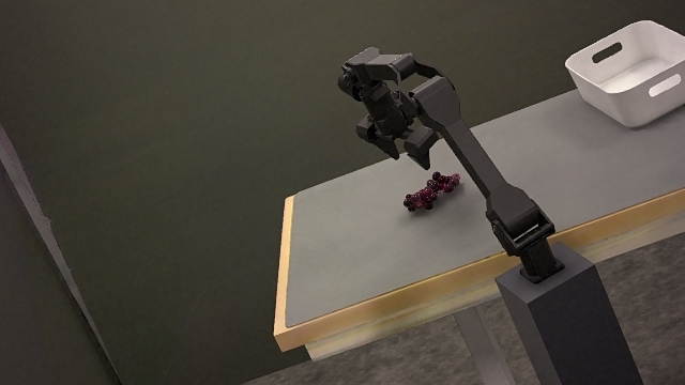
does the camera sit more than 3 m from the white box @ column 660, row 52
yes
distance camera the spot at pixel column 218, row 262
~4.65 m
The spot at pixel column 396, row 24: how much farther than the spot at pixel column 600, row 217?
~1.21 m
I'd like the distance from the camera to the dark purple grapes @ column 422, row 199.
~3.45 m
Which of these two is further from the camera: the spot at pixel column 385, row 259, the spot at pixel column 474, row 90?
the spot at pixel column 474, row 90
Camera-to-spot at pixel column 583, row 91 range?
~3.54 m
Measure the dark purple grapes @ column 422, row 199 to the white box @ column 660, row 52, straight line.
~0.61 m
